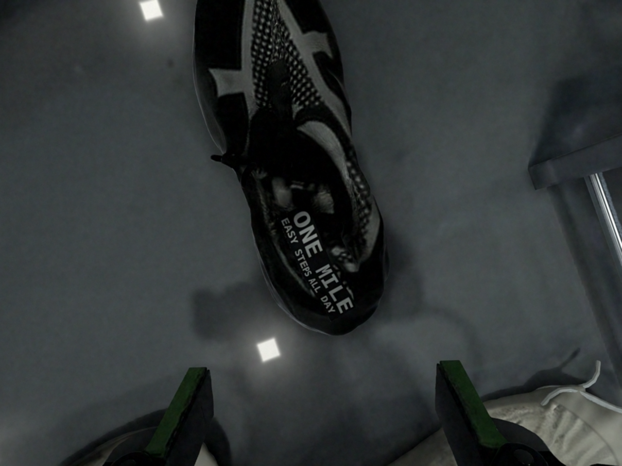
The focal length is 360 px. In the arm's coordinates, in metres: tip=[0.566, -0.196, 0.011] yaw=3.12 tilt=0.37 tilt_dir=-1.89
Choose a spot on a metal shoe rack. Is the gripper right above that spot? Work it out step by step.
Metal shoe rack: pixel (579, 164)
Going straight down, the gripper lands at: (309, 328)
Gap right in the picture ≈ 0.168 m
Gap up in the picture ≈ 0.096 m
Picture right, in the arm's axes = (cos(yaw), sin(yaw)) = (cos(3.12), sin(3.12)) = (-1.000, 0.022)
Picture up, in the arm's axes = (-sin(yaw), cos(yaw)) = (-0.022, -1.000)
Move = gap right · picture right + gap up · picture up = 0.168 · (-1.000, 0.022) + 0.096 · (-0.022, -1.000) = (-0.170, -0.092) m
Target = tip + move = (0.566, -0.196) + (-0.170, -0.092) = (0.396, -0.288) m
Distance to move = √((-0.170)² + (-0.092)²) = 0.193 m
Lined up (within 0.02 m)? 0.193 ≥ 0.02, so no
